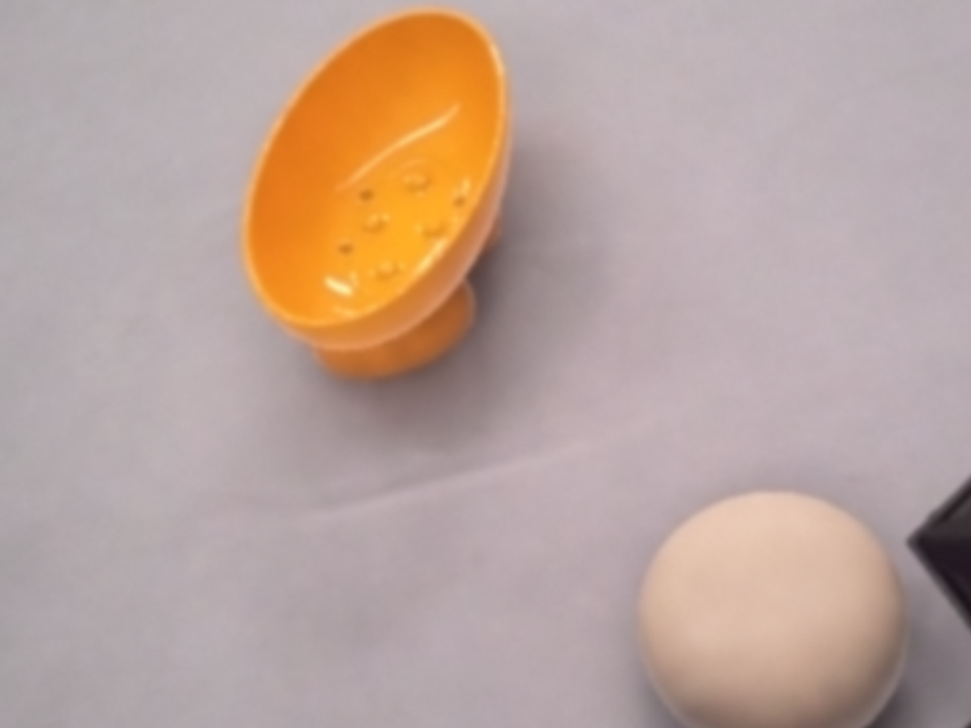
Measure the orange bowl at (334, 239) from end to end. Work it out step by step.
True size ≈ 12.4 cm
Edges: (325, 367), (437, 8)
Size in the image = √((437 - 325)² + (367 - 8)²) = 376 px
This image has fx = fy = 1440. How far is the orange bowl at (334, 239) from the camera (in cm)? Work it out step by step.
Distance from the camera = focal length · true size / size in the image = 1440 · 12.4 / 376 = 47.5 cm
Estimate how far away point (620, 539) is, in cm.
41.9
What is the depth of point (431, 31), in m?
0.478
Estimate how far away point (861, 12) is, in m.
0.524
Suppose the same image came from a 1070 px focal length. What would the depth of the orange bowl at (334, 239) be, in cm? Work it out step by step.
Distance from the camera = focal length · true size / size in the image = 1070 · 12.4 / 376 = 35.3 cm
